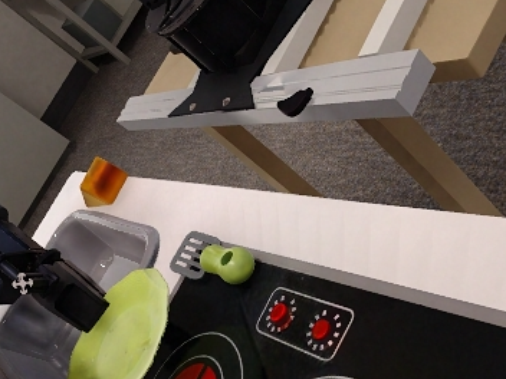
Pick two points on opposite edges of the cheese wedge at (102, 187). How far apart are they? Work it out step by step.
Real size ≈ 3.6 cm
Opposite edges: (84, 177), (117, 195)
Size in pixels = sqrt((117 - 84)^2 + (195 - 177)^2) = 38 px
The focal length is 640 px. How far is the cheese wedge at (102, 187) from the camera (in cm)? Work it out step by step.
Depth = focal length * real size / size in pixels = 640 * 3.6 / 38 = 60.6 cm
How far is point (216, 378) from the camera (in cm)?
37.0
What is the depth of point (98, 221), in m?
0.623
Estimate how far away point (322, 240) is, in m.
0.369
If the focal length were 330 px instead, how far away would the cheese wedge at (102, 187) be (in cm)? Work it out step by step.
Depth = focal length * real size / size in pixels = 330 * 3.6 / 38 = 31.3 cm
